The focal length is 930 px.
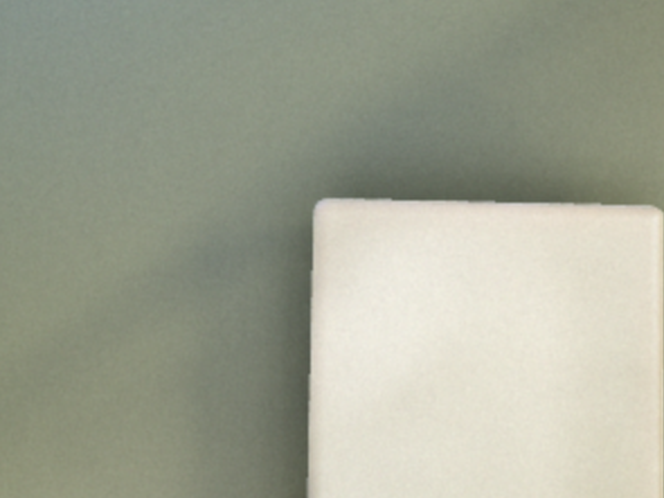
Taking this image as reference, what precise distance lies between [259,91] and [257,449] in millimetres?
62

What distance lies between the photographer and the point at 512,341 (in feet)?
0.430

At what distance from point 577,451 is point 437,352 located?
0.024m

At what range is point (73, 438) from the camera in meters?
0.163

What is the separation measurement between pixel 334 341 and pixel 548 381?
0.102ft

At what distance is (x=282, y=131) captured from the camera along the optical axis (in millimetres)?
164

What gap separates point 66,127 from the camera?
16.6 cm

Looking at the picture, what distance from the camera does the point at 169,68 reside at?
0.166 meters

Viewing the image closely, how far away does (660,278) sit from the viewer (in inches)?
5.17

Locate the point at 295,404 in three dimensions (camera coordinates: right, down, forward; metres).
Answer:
(-0.006, 0.027, 0.161)

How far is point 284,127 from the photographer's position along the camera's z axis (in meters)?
0.164

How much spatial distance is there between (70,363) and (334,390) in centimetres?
5.6

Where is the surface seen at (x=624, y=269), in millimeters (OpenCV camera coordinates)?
(42, 3, 131)

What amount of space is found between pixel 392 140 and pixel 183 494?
7.1cm

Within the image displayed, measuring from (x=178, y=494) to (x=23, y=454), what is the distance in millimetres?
27

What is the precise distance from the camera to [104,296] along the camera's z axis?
164 millimetres

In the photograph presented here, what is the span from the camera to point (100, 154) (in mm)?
166

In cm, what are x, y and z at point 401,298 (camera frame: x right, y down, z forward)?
(1.0, 0.7, 13.1)
